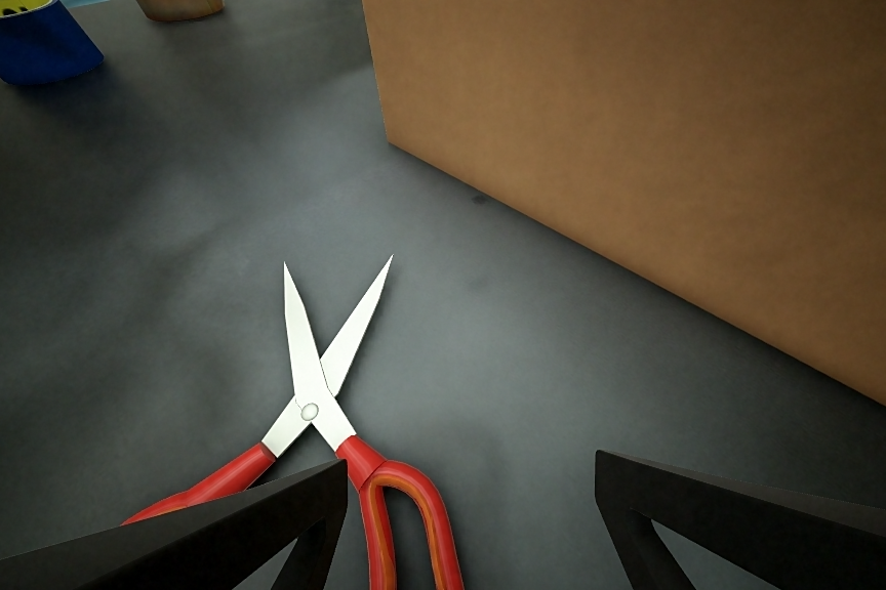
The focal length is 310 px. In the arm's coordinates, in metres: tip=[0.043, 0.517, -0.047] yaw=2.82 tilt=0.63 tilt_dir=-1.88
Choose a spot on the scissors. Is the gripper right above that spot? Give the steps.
Scissors: pixel (309, 367)
Where the gripper would land: (465, 485)
Gap right in the picture ≈ -0.067 m
Gap up in the picture ≈ 0.043 m
Picture right, in the arm's axes = (cos(yaw), sin(yaw)) = (cos(2.82), sin(2.82)) = (-0.949, 0.316)
Picture up, in the arm's axes = (-sin(yaw), cos(yaw)) = (-0.316, -0.949)
Move = gap right * picture right + gap up * picture up = -0.067 * (-0.949, 0.316) + 0.043 * (-0.316, -0.949) = (0.050, -0.062) m
New position = tip + move = (0.043, 0.517) + (0.050, -0.062) = (0.093, 0.455) m
Distance to move = sqrt(0.050^2 + (-0.062)^2) = 0.080 m
Lined up (within 0.02 m)? 0.080 >= 0.02, so no
